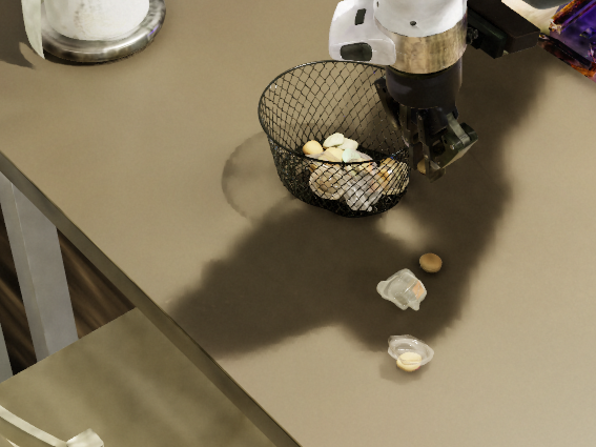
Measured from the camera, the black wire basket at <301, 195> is 1.77 metres away.
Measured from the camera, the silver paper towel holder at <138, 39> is 1.98 metres away.
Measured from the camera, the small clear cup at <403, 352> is 1.57 metres away.
